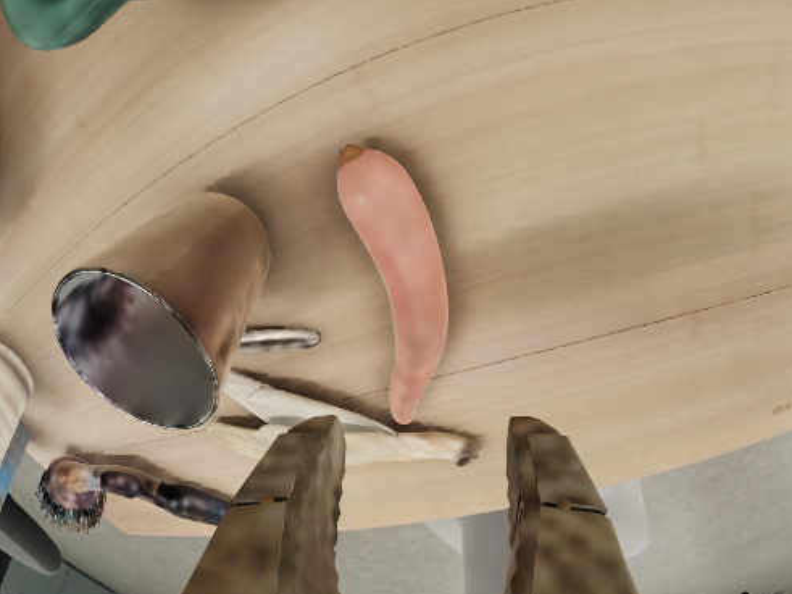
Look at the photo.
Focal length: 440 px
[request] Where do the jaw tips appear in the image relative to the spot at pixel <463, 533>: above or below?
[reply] above
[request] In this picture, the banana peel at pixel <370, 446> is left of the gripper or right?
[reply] left
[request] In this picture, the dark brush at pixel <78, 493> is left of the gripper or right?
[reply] left
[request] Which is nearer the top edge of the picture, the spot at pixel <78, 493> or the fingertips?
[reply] the fingertips
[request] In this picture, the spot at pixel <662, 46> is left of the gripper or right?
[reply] right
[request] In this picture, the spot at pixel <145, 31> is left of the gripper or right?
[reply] left
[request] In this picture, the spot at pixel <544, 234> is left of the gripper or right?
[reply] right
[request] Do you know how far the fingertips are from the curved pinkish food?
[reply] 6.2 cm
